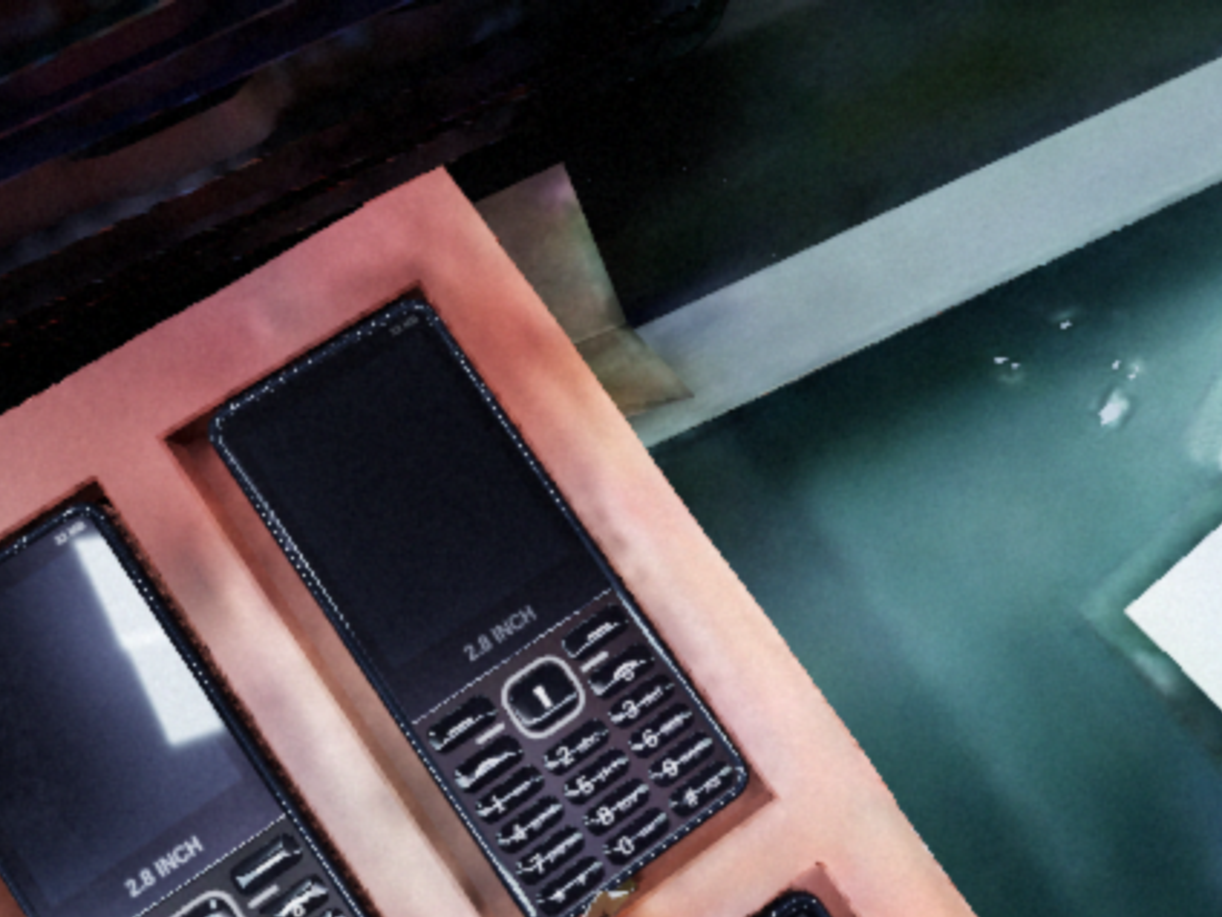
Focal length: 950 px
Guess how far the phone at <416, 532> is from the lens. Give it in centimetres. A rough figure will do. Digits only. 20
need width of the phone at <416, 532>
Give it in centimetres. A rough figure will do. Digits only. 5
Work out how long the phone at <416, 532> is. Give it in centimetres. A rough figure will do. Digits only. 13
